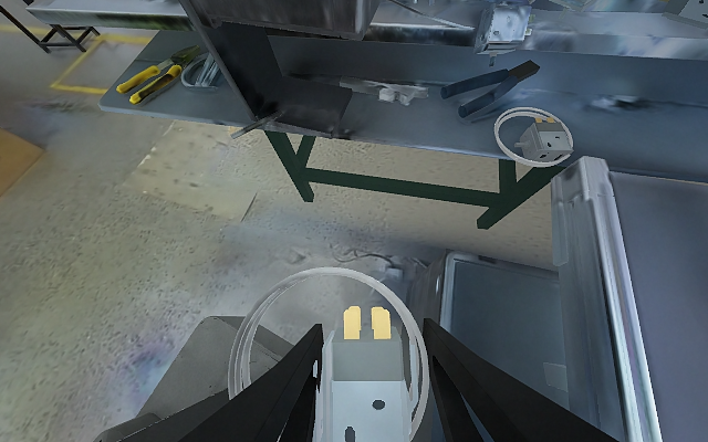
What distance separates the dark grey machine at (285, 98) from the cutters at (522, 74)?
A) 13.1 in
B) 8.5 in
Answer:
A) 13.1 in
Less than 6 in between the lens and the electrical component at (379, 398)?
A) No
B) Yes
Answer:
B) Yes
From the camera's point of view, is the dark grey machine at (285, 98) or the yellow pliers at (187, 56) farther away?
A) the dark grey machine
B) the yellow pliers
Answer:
B) the yellow pliers
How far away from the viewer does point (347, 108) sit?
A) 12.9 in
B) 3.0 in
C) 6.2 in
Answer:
A) 12.9 in
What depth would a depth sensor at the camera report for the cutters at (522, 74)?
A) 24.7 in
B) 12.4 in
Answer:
B) 12.4 in
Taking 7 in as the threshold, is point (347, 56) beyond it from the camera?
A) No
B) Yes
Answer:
B) Yes
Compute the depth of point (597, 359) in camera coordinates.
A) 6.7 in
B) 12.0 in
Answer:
A) 6.7 in
